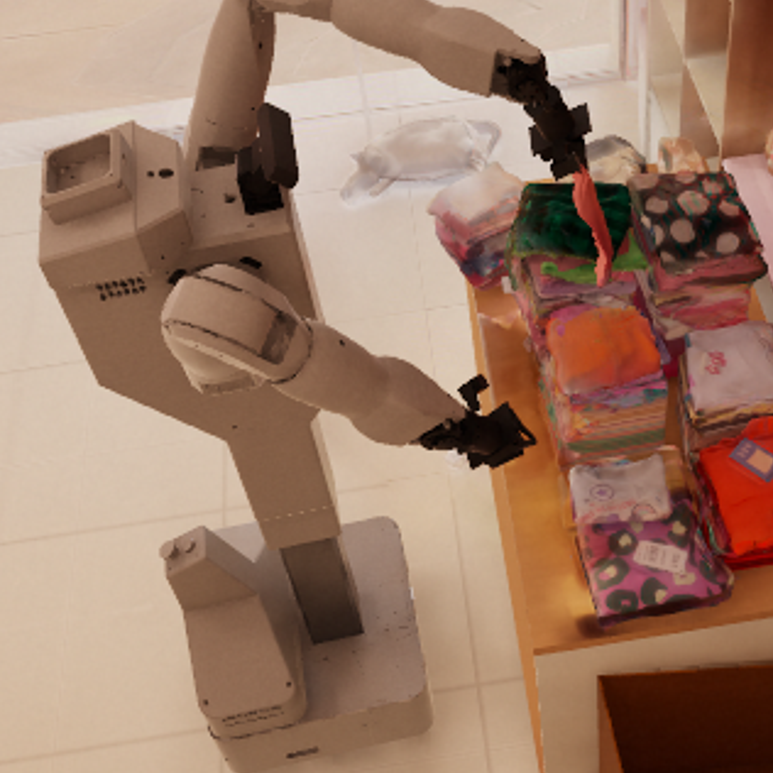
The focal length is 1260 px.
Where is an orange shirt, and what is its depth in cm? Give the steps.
Pixel: (627, 346)
Edge pixels: (555, 359), (652, 336)
Size in pixels = sqrt((652 - 555)^2 + (359 - 336)^2) = 100 px
Real size: about 17.5 cm
Distance = focal length * real size / size in pixels = 1260 * 17.5 / 100 = 220.5 cm
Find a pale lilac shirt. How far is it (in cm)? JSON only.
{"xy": [727, 382], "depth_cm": 223.3}
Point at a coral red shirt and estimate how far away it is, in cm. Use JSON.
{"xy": [588, 206], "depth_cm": 204.8}
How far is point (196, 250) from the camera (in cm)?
196.2
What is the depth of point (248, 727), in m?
2.786
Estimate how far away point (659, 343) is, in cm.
222.6
